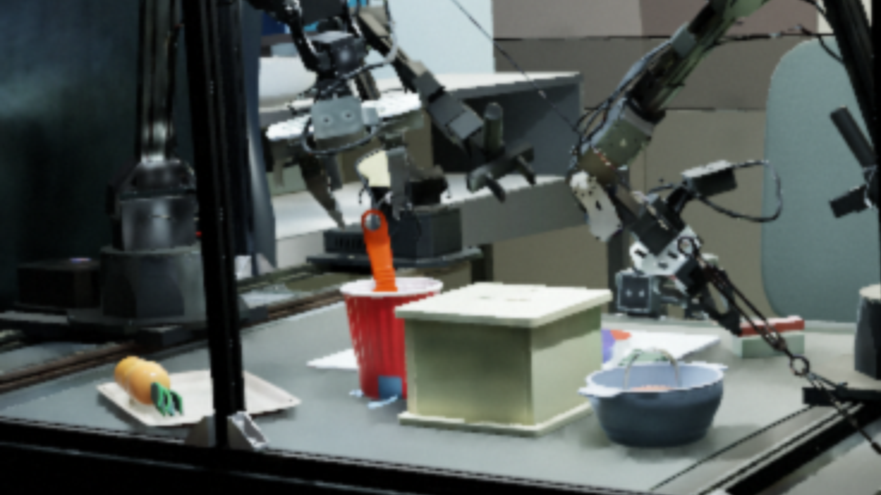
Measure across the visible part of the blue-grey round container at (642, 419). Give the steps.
Real size: about 11.1 cm
Edge pixels: (591, 406), (720, 406)
Apparent size = 720 - 591 = 129 px
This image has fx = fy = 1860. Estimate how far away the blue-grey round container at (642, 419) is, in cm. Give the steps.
Depth = focal length * real size / apparent size = 1860 * 11.1 / 129 = 160.0 cm
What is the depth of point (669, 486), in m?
1.482
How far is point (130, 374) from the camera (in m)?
1.809
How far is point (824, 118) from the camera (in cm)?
308.4
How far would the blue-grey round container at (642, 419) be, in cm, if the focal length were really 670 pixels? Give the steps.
Depth = focal length * real size / apparent size = 670 * 11.1 / 129 = 57.7 cm
